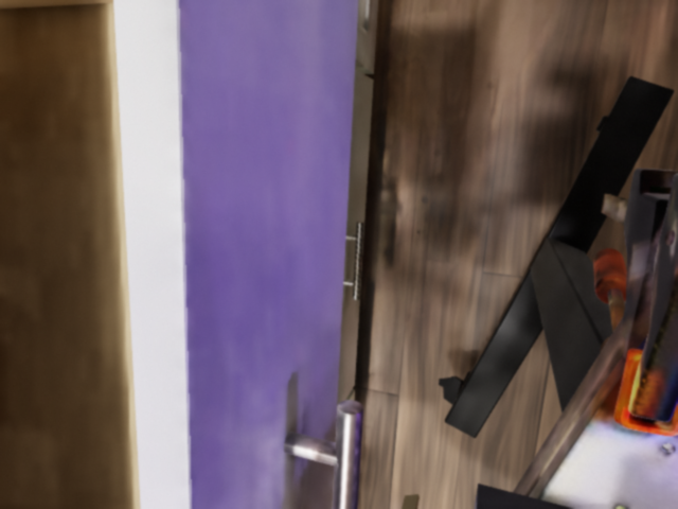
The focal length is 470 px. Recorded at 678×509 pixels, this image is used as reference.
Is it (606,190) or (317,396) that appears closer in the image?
(317,396)

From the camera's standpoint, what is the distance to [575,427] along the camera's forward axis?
0.769ft

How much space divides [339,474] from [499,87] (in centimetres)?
85.9

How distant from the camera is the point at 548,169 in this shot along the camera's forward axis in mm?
898

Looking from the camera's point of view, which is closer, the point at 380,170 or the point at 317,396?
the point at 317,396

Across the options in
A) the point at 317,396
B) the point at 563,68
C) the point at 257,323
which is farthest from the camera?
the point at 563,68

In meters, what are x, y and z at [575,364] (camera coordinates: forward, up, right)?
(0.383, -0.090, 0.194)

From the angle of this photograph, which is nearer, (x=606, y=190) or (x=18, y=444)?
(x=18, y=444)

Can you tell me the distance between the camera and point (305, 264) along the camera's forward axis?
0.721 feet

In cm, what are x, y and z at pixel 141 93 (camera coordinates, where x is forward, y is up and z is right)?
(12.3, 4.2, -5.2)

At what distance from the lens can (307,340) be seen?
235 millimetres

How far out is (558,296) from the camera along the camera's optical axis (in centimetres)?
53.7

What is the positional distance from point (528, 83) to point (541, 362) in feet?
1.828

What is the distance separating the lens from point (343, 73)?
240mm

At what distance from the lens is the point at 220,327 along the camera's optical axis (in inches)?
6.02

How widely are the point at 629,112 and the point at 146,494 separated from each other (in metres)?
0.841

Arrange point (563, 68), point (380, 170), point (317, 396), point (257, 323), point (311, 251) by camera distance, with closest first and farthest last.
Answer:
point (257, 323) → point (311, 251) → point (317, 396) → point (563, 68) → point (380, 170)

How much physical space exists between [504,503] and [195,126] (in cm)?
22.5

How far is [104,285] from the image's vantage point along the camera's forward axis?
30.3cm

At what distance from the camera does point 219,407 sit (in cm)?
15.8

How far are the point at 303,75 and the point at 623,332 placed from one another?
0.192 m

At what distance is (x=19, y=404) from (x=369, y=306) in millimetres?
781

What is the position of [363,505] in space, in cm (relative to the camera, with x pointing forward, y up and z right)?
(117.9, -63.1, 6.3)
